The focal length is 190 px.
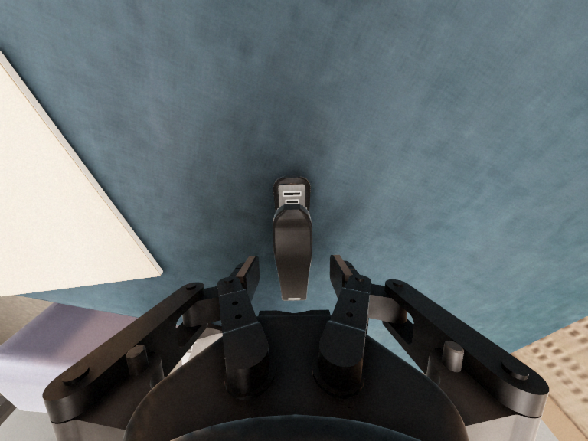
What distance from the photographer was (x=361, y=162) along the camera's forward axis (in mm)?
155

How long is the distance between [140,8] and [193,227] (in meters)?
0.153

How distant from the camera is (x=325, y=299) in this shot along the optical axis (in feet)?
0.810

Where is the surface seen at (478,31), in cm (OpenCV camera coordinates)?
(11.3, -11.6, 11.4)

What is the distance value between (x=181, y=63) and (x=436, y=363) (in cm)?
20.1

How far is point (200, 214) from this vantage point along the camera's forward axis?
178mm

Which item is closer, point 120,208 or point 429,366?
point 429,366

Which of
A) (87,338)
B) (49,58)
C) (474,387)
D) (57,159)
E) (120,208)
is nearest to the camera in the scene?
(474,387)

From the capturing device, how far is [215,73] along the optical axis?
12.3 cm

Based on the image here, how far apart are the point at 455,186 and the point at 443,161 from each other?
30 mm

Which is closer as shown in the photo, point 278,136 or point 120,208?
point 278,136

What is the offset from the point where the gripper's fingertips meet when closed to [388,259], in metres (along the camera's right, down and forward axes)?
(0.107, 0.007, 0.063)

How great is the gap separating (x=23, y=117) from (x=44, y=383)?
1.456 ft

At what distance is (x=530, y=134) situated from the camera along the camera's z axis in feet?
0.475

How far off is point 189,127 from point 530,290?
1.417ft

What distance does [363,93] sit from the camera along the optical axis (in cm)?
13.0

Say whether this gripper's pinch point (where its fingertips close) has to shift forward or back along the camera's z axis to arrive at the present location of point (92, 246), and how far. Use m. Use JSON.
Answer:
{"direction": "forward", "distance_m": 0.039}

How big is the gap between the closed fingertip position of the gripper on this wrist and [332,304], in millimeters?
139

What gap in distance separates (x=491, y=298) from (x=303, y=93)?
344mm

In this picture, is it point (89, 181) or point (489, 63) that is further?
point (89, 181)

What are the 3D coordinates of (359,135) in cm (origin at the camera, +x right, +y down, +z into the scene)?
(5.1, -6.6, 14.4)

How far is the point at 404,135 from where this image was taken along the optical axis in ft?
0.474

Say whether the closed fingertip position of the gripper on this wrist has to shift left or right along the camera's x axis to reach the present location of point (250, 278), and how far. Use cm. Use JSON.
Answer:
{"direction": "left", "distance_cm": 2.9}

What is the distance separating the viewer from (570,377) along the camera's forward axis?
30.0cm

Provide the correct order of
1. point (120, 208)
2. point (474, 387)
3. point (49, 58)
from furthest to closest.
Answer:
1. point (120, 208)
2. point (49, 58)
3. point (474, 387)

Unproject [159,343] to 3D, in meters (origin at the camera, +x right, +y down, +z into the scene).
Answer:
(-0.053, 0.048, 0.073)

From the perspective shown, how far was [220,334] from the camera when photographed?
0.898 feet
